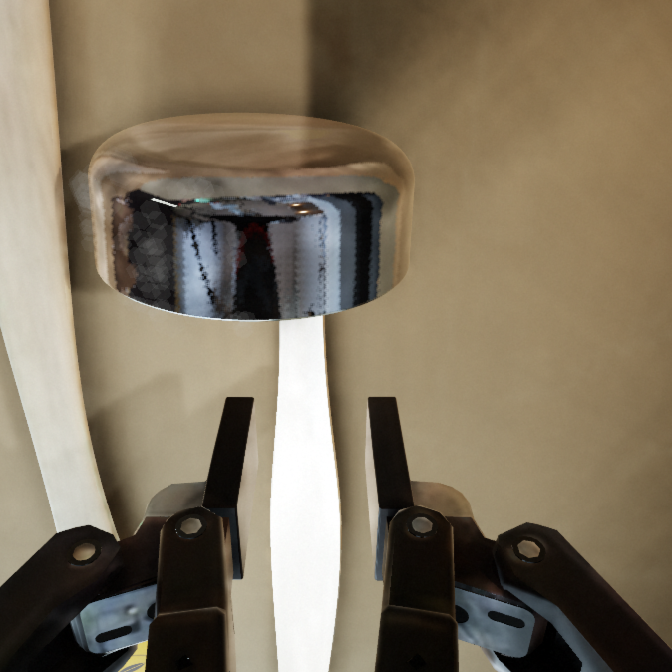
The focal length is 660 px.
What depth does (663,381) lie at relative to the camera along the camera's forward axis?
0.28 metres

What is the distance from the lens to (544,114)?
0.630 feet

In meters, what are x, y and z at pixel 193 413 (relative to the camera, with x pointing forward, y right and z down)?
(0.207, -0.045, 0.024)

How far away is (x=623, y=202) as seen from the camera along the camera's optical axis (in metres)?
0.22

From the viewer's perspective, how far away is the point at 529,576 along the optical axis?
0.11 metres

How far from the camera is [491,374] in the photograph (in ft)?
0.79

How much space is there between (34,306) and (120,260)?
0.04 meters

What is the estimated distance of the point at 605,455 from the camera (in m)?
0.29

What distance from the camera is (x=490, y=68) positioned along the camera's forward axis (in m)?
0.18

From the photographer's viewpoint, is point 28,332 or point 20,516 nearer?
point 28,332

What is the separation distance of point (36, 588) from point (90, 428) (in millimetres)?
91

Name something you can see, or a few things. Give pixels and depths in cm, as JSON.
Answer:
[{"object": "metal ladle", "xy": [235, 182], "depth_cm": 10.9}, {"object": "yellow spatula", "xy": [31, 263], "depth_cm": 14.5}]

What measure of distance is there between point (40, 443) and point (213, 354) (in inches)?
2.12

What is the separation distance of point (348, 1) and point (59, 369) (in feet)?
0.37

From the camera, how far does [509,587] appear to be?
11.6cm

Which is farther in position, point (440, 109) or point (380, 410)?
point (440, 109)

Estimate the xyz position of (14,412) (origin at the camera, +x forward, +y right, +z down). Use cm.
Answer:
(18.6, -9.1, 2.2)

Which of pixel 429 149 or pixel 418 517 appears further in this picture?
pixel 429 149
